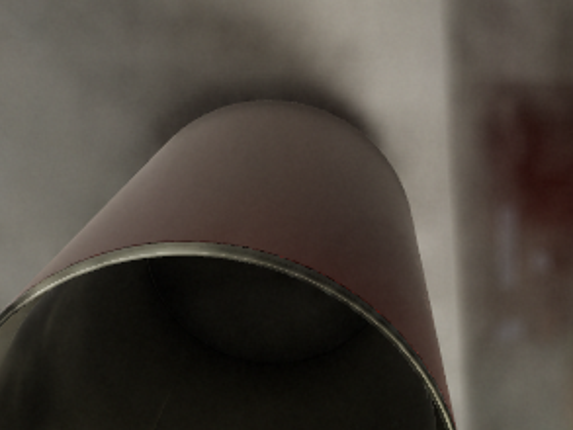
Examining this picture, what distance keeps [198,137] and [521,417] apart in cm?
11.8

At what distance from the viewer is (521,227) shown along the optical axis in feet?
1.226

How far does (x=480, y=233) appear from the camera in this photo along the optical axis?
0.378 metres

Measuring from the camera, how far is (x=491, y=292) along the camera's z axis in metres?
0.382

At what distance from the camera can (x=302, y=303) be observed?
0.377 metres

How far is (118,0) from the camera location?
1.205 feet

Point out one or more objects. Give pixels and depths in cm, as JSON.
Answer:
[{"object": "dark red tumbler", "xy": [296, 331], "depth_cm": 38.0}]

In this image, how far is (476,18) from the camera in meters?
0.362

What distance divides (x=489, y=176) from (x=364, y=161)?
4.5cm

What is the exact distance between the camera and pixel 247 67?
370mm

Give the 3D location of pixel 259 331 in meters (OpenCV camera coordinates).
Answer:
(-0.007, 0.029, 0.380)

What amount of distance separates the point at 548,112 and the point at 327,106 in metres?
0.053

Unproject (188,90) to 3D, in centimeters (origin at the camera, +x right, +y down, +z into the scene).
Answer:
(-2.3, -3.0, 37.3)

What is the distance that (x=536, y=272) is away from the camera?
0.375 metres
